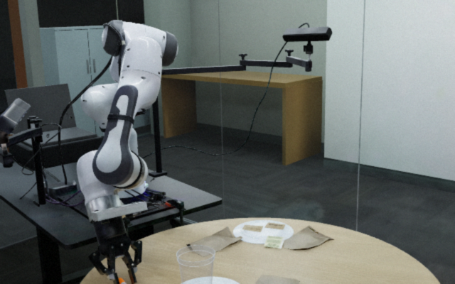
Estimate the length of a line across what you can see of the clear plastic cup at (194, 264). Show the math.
Physical size ≈ 7.9 cm
Opposite edges: (179, 264), (213, 264)
Size in pixels = 213 - 179 = 34 px
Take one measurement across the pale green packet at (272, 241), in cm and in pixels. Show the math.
Physical size ≈ 5.1 cm
Opposite edges: (265, 240), (282, 243)
Size in pixels = sqrt((282 - 265)^2 + (243 - 240)^2) = 17 px
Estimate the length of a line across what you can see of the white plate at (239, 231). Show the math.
Physical size ≈ 18.8 cm
Opposite edges: (233, 232), (293, 232)
Size in pixels = 293 - 233 = 60 px
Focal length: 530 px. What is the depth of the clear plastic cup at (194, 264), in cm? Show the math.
Depth = focal length * physical size / size in pixels = 530 * 7.9 / 34 = 123.1 cm
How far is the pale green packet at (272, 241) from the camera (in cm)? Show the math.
Depth = focal length * physical size / size in pixels = 530 * 5.1 / 17 = 159.0 cm
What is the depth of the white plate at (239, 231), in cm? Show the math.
Depth = focal length * physical size / size in pixels = 530 * 18.8 / 60 = 166.1 cm
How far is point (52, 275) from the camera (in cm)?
268.5
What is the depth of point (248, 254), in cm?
152.1
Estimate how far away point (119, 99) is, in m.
1.35
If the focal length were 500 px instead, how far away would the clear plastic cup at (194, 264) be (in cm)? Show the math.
Depth = focal length * physical size / size in pixels = 500 * 7.9 / 34 = 116.2 cm
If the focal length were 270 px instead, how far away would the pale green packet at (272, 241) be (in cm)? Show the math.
Depth = focal length * physical size / size in pixels = 270 * 5.1 / 17 = 81.0 cm
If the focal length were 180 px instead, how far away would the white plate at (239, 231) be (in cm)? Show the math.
Depth = focal length * physical size / size in pixels = 180 * 18.8 / 60 = 56.4 cm
